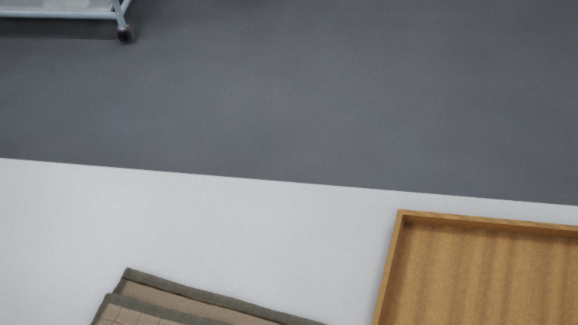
**How much distance separates the camera from the wooden tray wall at pixel column 559, row 231?**
Roughly 1.32 meters.

**Tell me: the spot at pixel column 447, row 250 or the spot at pixel column 88, row 69, which is nearer the camera?**
The spot at pixel column 447, row 250 is in front.

**From the camera, how far is the spot at pixel column 480, row 76?**
It's roughly 2.63 meters from the lens.

**Depth estimate for the spot at pixel column 290, row 160, please.**
Maybe 2.57 meters.

